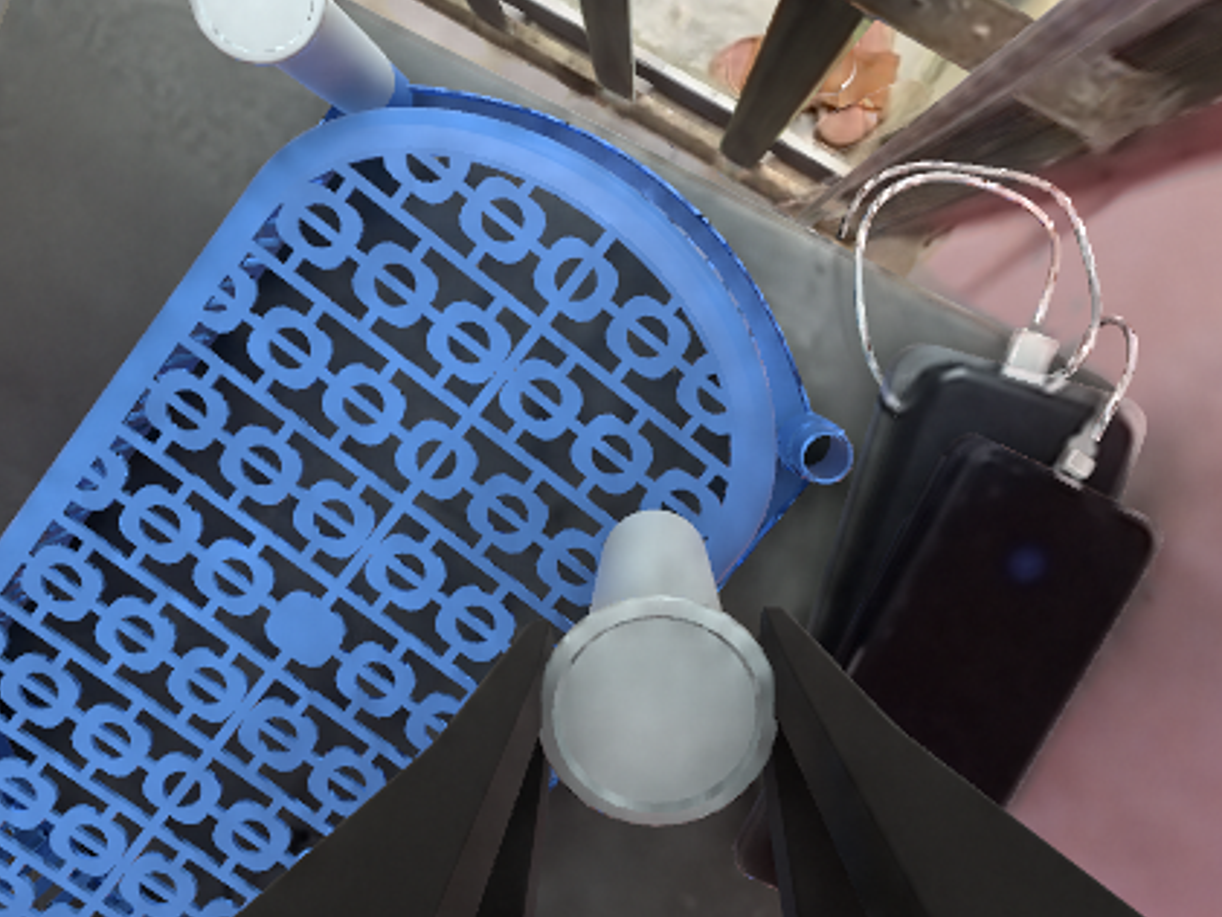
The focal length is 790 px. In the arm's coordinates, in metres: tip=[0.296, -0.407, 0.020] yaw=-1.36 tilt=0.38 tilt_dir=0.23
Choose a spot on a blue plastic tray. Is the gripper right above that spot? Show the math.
Blue plastic tray: at (692, 256)
Where the gripper would land: (650, 487)
Offset right in the image ≈ 0.011 m
Offset up in the image ≈ 0.065 m
Image right, in the arm's axes = (cos(yaw), sin(yaw)) = (cos(-1.36), sin(-1.36)) = (0.209, -0.978)
Image up, in the arm's axes = (-sin(yaw), cos(yaw)) = (0.978, 0.209)
Move = offset right × image right + offset up × image up = 0.011 × (0.209, -0.978) + 0.065 × (0.978, 0.209) = (0.066, 0.003) m
Target = tip + move = (0.296, -0.407) + (0.066, 0.003) = (0.362, -0.404) m
Length of the move = √(0.066² + 0.003²) = 0.066 m
Lined up (within 0.02 m)? 0.066 ≥ 0.02, so no
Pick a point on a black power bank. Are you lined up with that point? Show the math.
Black power bank: at (970, 387)
Where the gripper would land: (650, 487)
Offset right in the image ≈ 0.107 m
Offset up in the image ≈ 0.026 m
Image right, in the arm's axes = (cos(yaw), sin(yaw)) = (cos(-1.36), sin(-1.36)) = (0.209, -0.978)
Image up, in the arm's axes = (-sin(yaw), cos(yaw)) = (0.978, 0.209)
Move = offset right × image right + offset up × image up = 0.107 × (0.209, -0.978) + 0.026 × (0.978, 0.209) = (0.048, -0.099) m
Target = tip + move = (0.296, -0.407) + (0.048, -0.099) = (0.344, -0.506) m
Length of the move = √(0.048² + (-0.099)²) = 0.110 m
Lined up (within 0.02 m)? 0.110 ≥ 0.02, so no
